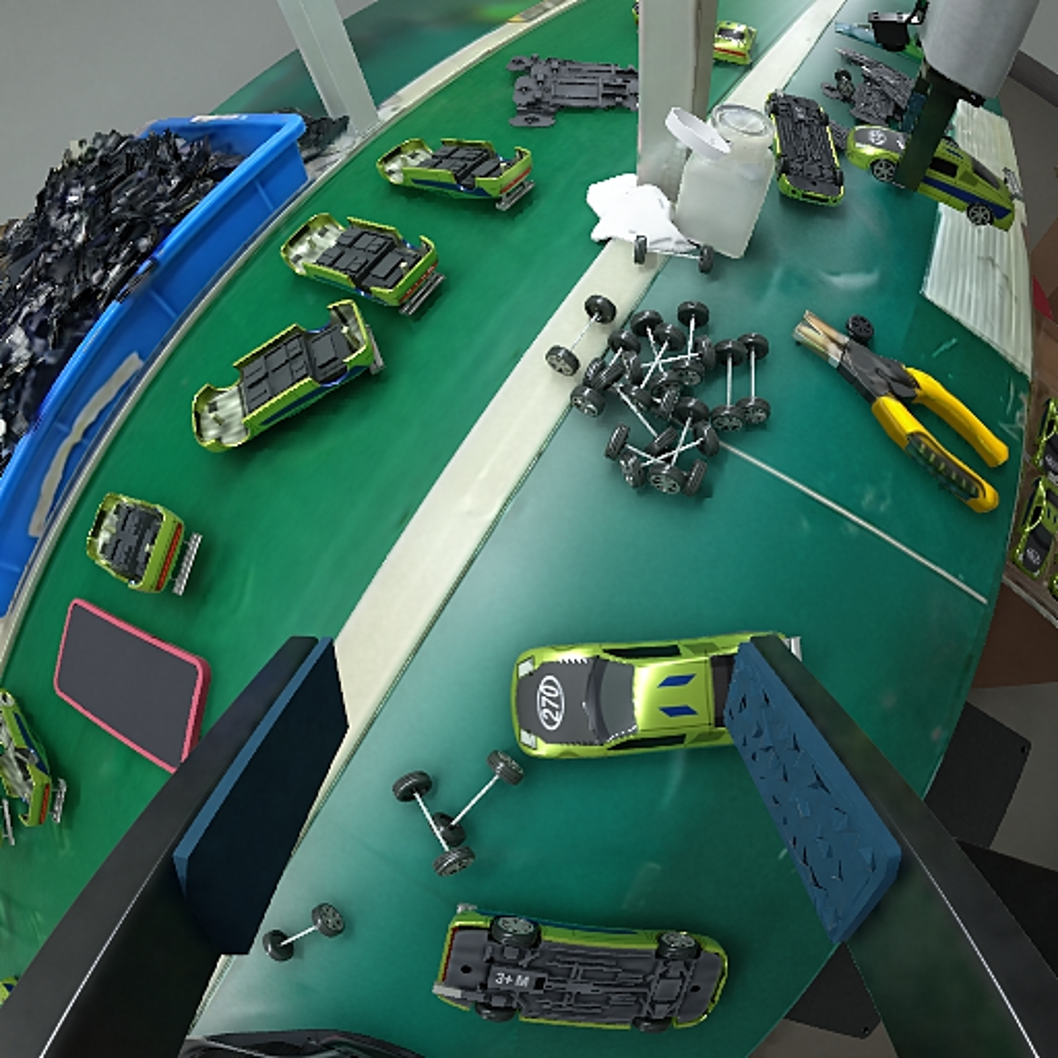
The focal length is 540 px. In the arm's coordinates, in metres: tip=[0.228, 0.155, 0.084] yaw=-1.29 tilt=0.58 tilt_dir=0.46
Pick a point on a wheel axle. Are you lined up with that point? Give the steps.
Wheel axle: pixel (662, 482)
Going straight down, the gripper lands at: (570, 686)
Error right in the picture ≈ 0.049 m
Error up in the picture ≈ 0.100 m
Picture right, in the arm's axes = (cos(yaw), sin(yaw)) = (cos(-1.29), sin(-1.29)) = (0.277, -0.961)
Picture up, in the arm's axes = (-sin(yaw), cos(yaw)) = (0.961, 0.277)
Move = error right × picture right + error up × picture up = 0.049 × (0.277, -0.961) + 0.100 × (0.961, 0.277) = (0.110, -0.019) m
New position = tip + move = (0.228, 0.155) + (0.110, -0.019) = (0.338, 0.136) m
Length of the move = √(0.110² + (-0.019)²) = 0.112 m
Lined up (within 0.02 m)? 0.112 ≥ 0.02, so no
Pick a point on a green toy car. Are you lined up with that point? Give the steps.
Green toy car: pixel (968, 182)
Going straight down, the gripper lands at: (570, 686)
Error right in the picture ≈ 0.296 m
Error up in the picture ≈ 0.294 m
Picture right, in the arm's axes = (cos(yaw), sin(yaw)) = (cos(-1.29), sin(-1.29)) = (0.277, -0.961)
Picture up, in the arm's axes = (-sin(yaw), cos(yaw)) = (0.961, 0.277)
Move = error right × picture right + error up × picture up = 0.296 × (0.277, -0.961) + 0.294 × (0.961, 0.277) = (0.365, -0.203) m
New position = tip + move = (0.228, 0.155) + (0.365, -0.203) = (0.593, -0.048) m
Length of the move = √(0.365² + (-0.203)²) = 0.418 m
Lined up (within 0.02 m)? 0.418 ≥ 0.02, so no
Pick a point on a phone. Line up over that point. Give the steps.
Phone: pixel (100, 651)
Going straight down, the gripper lands at: (570, 686)
Error right in the picture ≈ -0.341 m
Error up in the picture ≈ -0.001 m
Picture right, in the arm's axes = (cos(yaw), sin(yaw)) = (cos(-1.29), sin(-1.29)) = (0.277, -0.961)
Picture up, in the arm's axes = (-sin(yaw), cos(yaw)) = (0.961, 0.277)
Move = error right × picture right + error up × picture up = -0.341 × (0.277, -0.961) + (-0.001) × (0.961, 0.277) = (-0.095, 0.327) m
New position = tip + move = (0.228, 0.155) + (-0.095, 0.327) = (0.133, 0.482) m
Length of the move = √((-0.095)² + 0.327²) = 0.341 m
Lined up before moving (within 0.02 m)? 0.341 ≥ 0.02, so no
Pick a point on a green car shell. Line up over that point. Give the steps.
Green car shell: pixel (399, 265)
Going straight down, the gripper lands at: (570, 686)
Error right in the picture ≈ -0.111 m
Error up in the picture ≈ 0.275 m
Picture right, in the arm's axes = (cos(yaw), sin(yaw)) = (cos(-1.29), sin(-1.29)) = (0.277, -0.961)
Picture up, in the arm's axes = (-sin(yaw), cos(yaw)) = (0.961, 0.277)
Move = error right × picture right + error up × picture up = -0.111 × (0.277, -0.961) + 0.275 × (0.961, 0.277) = (0.234, 0.183) m
New position = tip + move = (0.228, 0.155) + (0.234, 0.183) = (0.462, 0.338) m
Length of the move = √(0.234² + 0.183²) = 0.297 m
Lined up before moving (within 0.02 m)? 0.297 ≥ 0.02, so no
